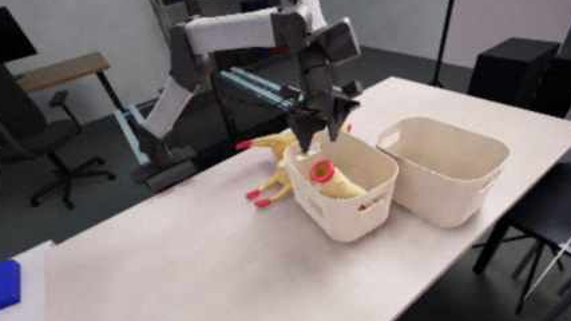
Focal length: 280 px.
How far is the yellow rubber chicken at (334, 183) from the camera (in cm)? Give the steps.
Physical span ≈ 9.2 cm
Edges: (314, 166), (350, 197)
Apparent span = √((350 - 314)² + (197 - 166)²) = 48 px
Depth = focal length × physical span / apparent span = 280 × 9.2 / 48 = 53.7 cm
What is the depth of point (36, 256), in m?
0.742
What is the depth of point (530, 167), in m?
0.713
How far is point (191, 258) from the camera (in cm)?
65.7
